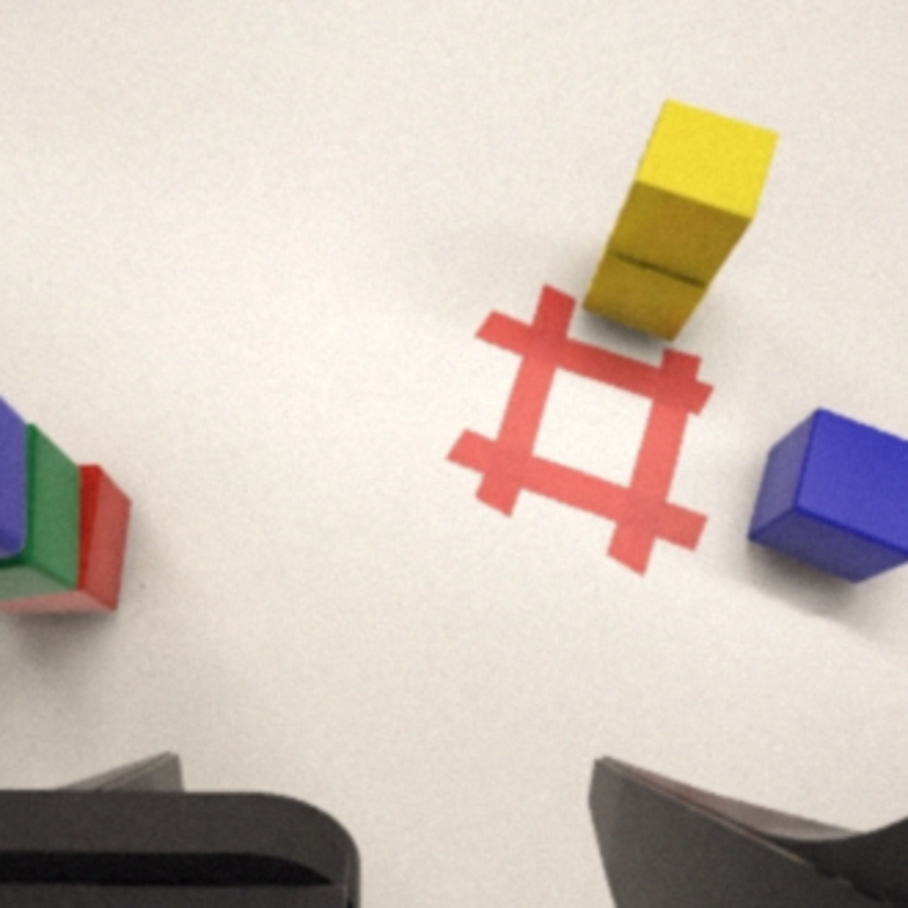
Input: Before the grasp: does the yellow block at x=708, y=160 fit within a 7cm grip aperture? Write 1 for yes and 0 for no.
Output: 1
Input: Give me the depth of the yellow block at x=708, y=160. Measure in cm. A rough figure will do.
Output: Looks like 34cm.
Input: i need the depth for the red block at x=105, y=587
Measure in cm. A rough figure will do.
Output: Its depth is about 34cm.
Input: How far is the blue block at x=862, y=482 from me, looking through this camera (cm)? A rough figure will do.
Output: The depth is 33cm.
